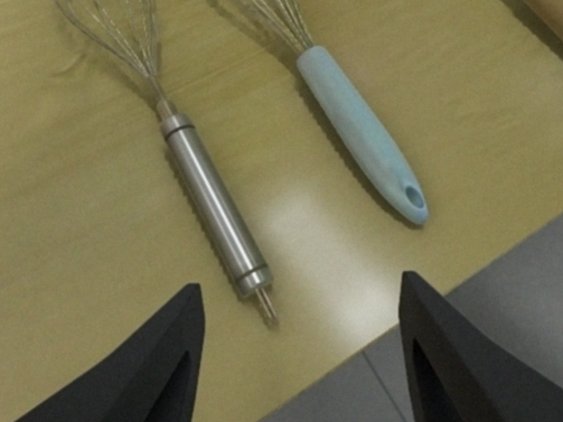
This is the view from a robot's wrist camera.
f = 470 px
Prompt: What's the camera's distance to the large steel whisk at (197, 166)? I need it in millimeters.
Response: about 259 millimeters

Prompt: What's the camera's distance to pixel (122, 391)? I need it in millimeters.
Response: about 74 millimeters

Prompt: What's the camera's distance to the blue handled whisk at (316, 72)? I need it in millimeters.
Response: about 278 millimeters

